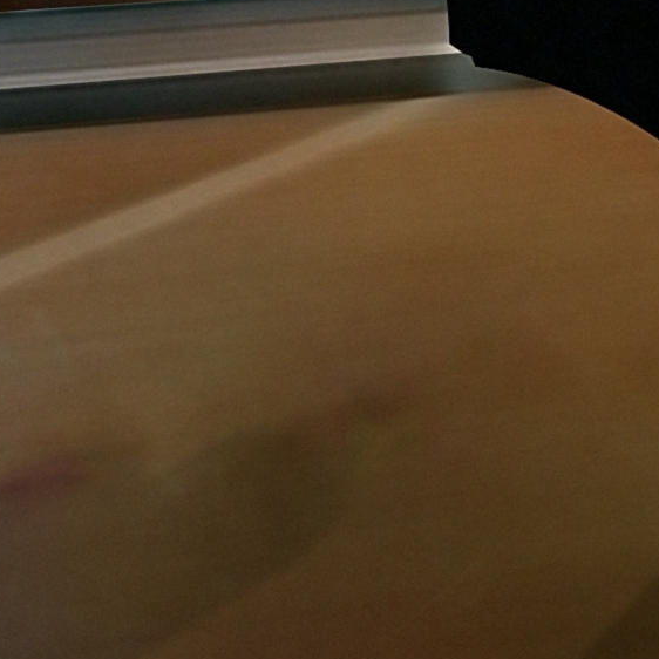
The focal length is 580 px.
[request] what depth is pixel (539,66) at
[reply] 0.016 meters
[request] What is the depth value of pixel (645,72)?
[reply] 0.015 meters
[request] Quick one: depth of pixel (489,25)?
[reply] 0.016 meters
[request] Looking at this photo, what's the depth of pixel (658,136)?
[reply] 0.015 meters
